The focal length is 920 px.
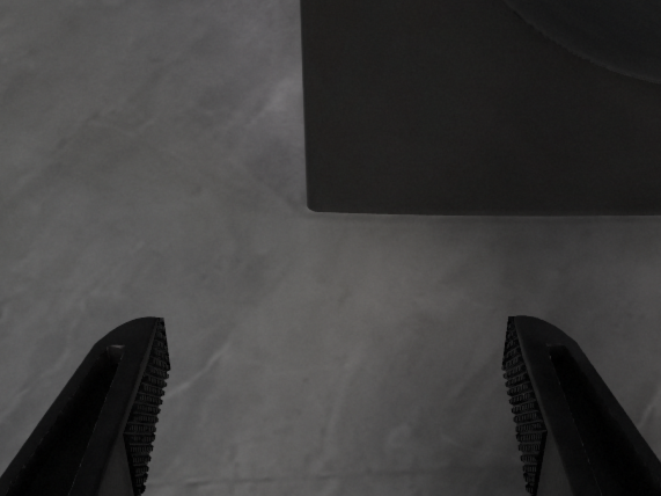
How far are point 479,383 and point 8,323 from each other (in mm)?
410

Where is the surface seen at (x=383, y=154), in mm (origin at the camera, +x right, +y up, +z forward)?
(45, 78, 769)

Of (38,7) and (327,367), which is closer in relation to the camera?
(327,367)

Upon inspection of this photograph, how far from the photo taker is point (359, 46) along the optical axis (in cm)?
66.0

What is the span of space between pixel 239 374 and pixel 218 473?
3.36 inches

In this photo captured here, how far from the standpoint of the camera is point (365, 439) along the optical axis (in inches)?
29.57

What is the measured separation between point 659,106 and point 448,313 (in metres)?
0.246

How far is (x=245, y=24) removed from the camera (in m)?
0.983

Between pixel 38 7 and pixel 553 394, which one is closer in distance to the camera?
pixel 553 394

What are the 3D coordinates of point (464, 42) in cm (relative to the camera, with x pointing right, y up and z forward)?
(9.6, 14.6, 65.3)

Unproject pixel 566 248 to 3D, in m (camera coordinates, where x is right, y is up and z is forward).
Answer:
(0.217, -0.001, 0.842)

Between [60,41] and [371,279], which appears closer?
[371,279]

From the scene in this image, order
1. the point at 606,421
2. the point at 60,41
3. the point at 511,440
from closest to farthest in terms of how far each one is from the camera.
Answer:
1. the point at 606,421
2. the point at 511,440
3. the point at 60,41

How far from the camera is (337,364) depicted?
2.575 feet

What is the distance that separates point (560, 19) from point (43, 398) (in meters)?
0.508

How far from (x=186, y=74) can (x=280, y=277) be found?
25.9 cm

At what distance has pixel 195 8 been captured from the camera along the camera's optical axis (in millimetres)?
995

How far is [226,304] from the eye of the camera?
2.671 feet

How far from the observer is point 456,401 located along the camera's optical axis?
767mm

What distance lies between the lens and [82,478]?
101 millimetres

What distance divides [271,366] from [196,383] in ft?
0.212

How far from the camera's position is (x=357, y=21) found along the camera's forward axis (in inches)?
25.10

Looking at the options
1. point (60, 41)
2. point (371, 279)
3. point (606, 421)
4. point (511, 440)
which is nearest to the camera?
point (606, 421)
